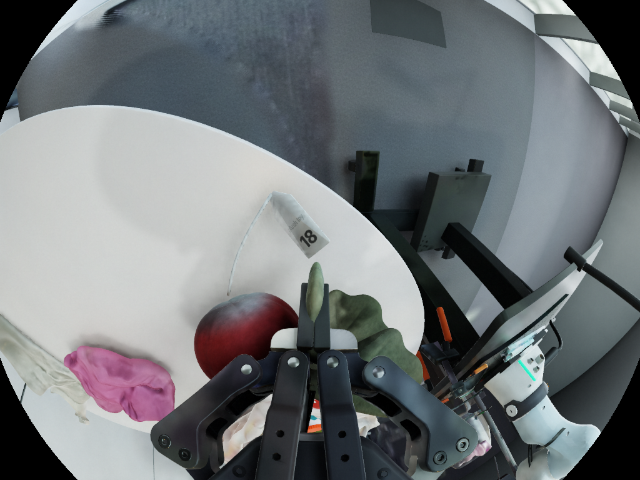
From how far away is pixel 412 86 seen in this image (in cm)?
80.7

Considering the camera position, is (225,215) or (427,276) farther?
(427,276)

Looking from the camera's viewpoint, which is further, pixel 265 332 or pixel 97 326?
pixel 97 326

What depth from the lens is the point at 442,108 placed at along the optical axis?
2.909 ft

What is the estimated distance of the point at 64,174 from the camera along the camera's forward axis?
0.09 metres

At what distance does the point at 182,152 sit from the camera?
12.0cm

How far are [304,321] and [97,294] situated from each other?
220 mm

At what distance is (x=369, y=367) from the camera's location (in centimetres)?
8.1

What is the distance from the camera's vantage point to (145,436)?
2.756 ft

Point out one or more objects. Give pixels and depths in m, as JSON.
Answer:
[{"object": "pink cloth", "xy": [154, 394], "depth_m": 0.202}]

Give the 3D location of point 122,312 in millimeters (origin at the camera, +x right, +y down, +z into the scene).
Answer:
(-202, 75, 173)

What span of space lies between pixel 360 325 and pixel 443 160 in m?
1.17

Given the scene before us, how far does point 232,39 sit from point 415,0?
2.559 feet

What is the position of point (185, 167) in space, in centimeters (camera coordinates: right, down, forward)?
(-8.4, -4.6, 12.6)

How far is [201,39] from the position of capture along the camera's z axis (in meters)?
0.53

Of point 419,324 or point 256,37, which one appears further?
point 256,37

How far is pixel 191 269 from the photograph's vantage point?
16.7 cm

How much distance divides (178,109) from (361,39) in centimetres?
73.7
